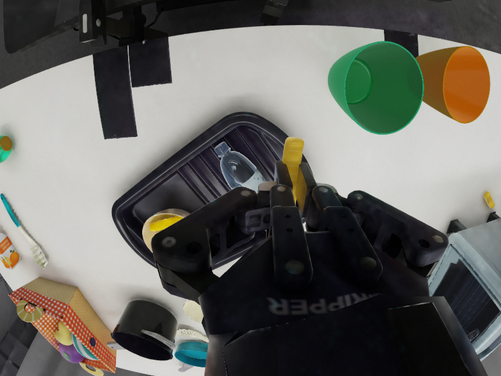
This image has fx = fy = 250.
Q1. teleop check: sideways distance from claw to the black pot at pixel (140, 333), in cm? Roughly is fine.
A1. Left: 21 cm.

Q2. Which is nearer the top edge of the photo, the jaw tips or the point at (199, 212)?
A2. The jaw tips.

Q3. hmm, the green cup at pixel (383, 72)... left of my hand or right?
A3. Right.

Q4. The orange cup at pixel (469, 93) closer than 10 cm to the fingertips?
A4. No.

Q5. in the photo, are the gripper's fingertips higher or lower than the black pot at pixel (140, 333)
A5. Higher.

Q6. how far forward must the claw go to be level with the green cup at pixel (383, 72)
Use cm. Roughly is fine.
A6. 9 cm.

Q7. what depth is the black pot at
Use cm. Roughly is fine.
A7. 31 cm.

